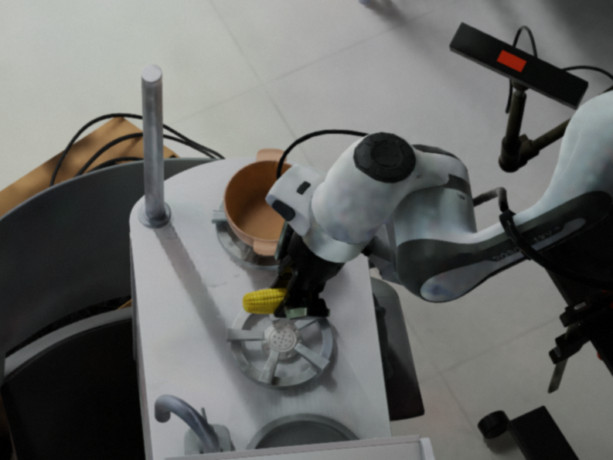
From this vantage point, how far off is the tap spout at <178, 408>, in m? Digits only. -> 3.72
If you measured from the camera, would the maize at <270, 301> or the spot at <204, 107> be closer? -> maize at <270, 301>
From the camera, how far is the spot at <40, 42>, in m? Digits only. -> 5.21
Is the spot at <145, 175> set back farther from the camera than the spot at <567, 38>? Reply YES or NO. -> NO.
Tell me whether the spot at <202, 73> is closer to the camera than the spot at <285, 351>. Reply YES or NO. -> NO.
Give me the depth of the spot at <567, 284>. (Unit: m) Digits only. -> 4.17
